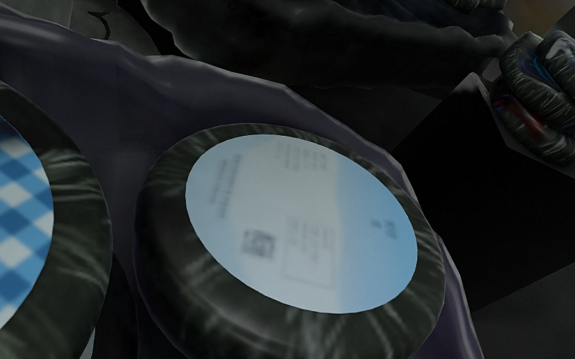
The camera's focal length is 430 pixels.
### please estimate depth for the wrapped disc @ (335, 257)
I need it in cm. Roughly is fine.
The depth is 24 cm.

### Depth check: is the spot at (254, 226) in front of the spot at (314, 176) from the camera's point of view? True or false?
true

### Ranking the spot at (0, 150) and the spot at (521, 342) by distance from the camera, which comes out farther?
The more distant is the spot at (521, 342).

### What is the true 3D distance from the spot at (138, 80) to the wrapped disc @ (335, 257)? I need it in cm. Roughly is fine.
roughly 20 cm

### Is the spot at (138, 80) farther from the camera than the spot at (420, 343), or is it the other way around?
I'd go with the spot at (138, 80).

